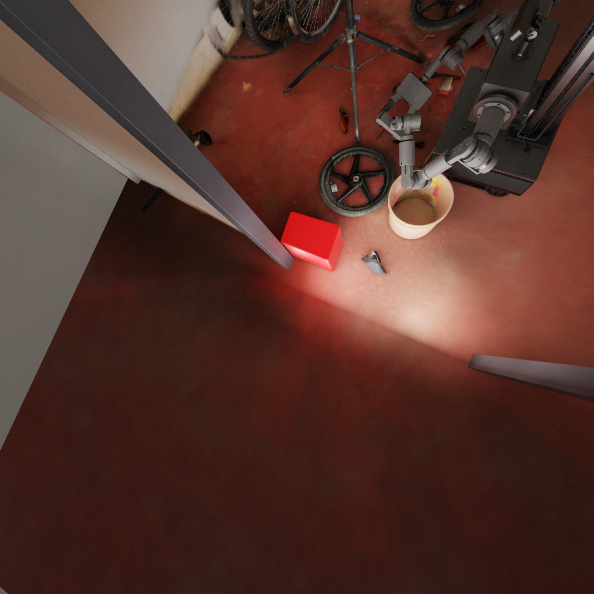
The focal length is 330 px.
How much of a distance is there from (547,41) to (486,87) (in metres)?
0.272

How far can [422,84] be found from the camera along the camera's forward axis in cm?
185.8

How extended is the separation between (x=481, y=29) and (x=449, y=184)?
77.9 cm

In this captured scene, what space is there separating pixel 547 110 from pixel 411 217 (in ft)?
2.684

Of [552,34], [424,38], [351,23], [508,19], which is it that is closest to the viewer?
[552,34]

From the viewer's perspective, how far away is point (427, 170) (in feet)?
5.132

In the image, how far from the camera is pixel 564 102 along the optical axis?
1427mm

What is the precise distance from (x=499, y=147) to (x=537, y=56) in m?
0.424

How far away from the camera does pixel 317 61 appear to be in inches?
85.62

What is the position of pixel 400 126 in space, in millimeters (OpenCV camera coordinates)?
(493, -811, 1579)

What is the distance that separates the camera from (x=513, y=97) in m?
1.368

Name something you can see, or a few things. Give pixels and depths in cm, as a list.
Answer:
- red box (305, 246): 190.9 cm
- bike repair stand (351, 19): 189.9 cm

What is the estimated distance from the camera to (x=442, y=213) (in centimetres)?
192.2

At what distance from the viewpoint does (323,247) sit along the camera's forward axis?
6.188ft

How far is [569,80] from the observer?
129.5 centimetres

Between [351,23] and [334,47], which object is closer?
[351,23]

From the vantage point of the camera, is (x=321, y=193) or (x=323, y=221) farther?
(x=321, y=193)

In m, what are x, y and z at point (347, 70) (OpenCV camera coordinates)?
(0.347, -1.550, 2.269)
